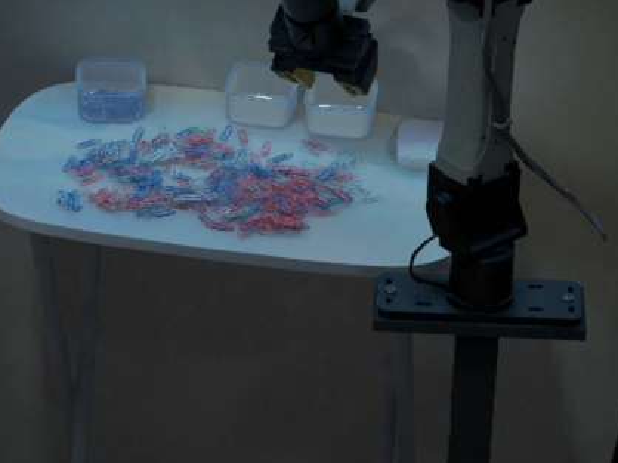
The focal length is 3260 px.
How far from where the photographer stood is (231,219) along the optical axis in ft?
11.05

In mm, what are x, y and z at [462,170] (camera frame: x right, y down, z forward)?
(147, -58, 3125)

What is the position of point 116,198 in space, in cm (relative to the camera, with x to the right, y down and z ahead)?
(-20.0, -3.4, 338.7)

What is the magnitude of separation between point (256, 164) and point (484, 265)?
0.37 metres

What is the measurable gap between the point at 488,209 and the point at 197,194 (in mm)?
383

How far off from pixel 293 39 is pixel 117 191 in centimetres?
25.3

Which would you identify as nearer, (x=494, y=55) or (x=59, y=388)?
(x=494, y=55)

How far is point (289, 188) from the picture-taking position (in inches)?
134.72

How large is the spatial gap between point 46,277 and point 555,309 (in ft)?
1.97

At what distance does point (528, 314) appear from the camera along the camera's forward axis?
125.82 inches

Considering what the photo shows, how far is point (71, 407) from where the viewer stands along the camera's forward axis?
145.63 inches

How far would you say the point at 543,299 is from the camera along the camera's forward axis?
10.561ft

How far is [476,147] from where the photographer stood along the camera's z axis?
10.209 feet

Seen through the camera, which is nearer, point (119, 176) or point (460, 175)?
point (460, 175)

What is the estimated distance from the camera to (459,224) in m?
3.15

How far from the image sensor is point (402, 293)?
3220 millimetres

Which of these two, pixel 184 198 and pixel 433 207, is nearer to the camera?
pixel 433 207
